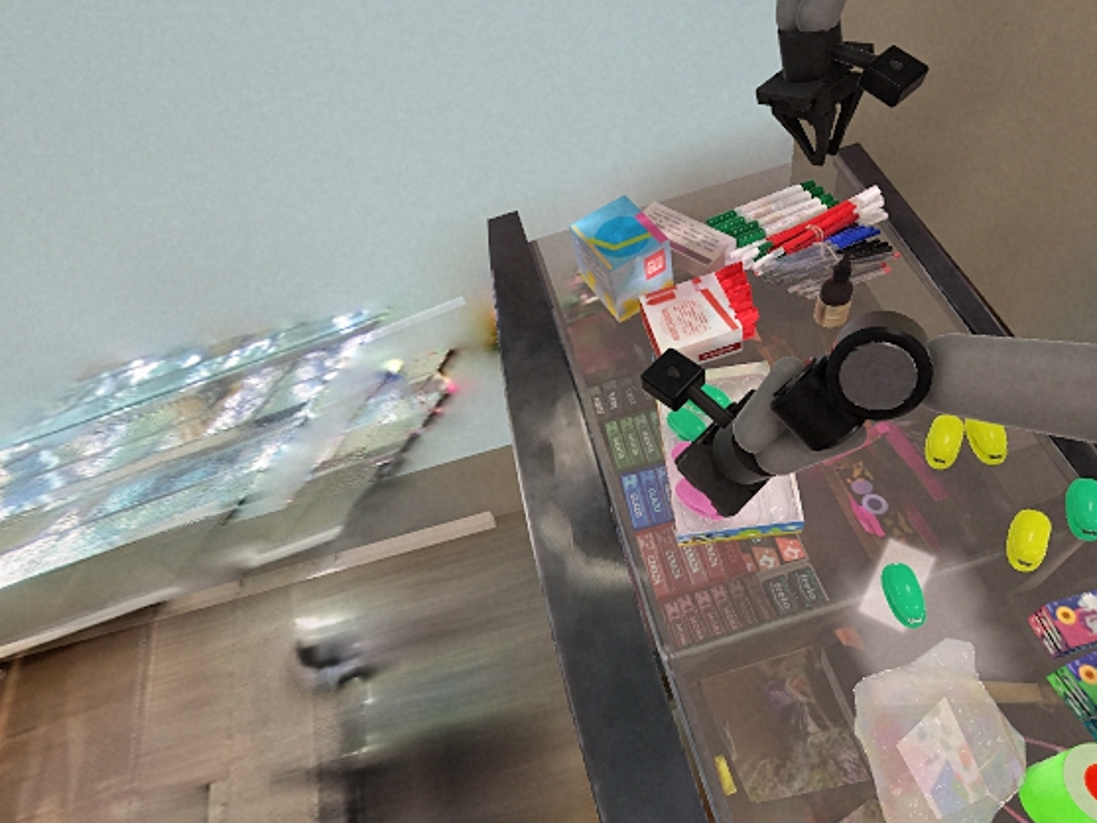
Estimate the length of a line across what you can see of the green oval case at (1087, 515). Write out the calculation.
Physical size ≈ 5.9 cm
Edge pixels: (1087, 478), (1087, 541)
Apparent size = 541 - 478 = 63 px
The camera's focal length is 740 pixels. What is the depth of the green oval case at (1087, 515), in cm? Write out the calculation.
Distance = focal length · physical size / apparent size = 740 · 5.9 / 63 = 69.3 cm
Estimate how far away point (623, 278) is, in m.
0.89
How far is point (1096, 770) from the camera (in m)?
0.54
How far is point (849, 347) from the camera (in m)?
0.48
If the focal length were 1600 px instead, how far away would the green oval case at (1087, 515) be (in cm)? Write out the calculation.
Distance = focal length · physical size / apparent size = 1600 · 5.9 / 63 = 149.8 cm
